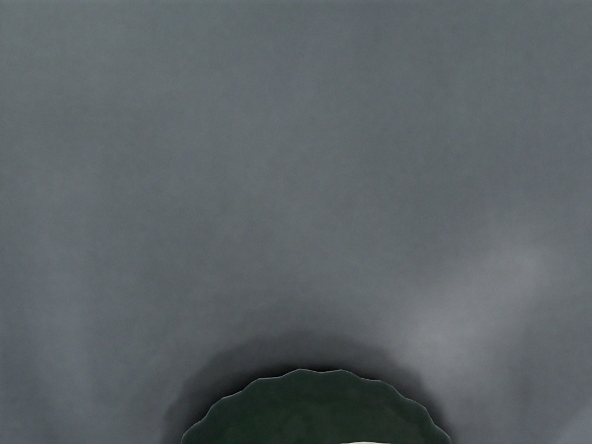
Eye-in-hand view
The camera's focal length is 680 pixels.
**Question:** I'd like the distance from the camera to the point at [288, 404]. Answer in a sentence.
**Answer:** From the viewpoint of this photo, the point at [288, 404] is 9.4 cm away.

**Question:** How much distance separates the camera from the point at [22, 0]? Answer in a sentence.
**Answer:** Measured from the camera, the point at [22, 0] is 8.3 cm away.

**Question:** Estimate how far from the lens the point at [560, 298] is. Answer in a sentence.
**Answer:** In camera coordinates, the point at [560, 298] has a depth of 9.7 cm.

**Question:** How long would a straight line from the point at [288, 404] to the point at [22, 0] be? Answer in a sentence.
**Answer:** The distance separating the point at [288, 404] and the point at [22, 0] is roughly 6.2 cm.

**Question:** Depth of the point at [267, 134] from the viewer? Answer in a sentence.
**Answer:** The point at [267, 134] has a depth from the camera of 8.9 cm.

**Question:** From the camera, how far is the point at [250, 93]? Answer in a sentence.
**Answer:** The camera is separated from the point at [250, 93] by 8.7 cm.

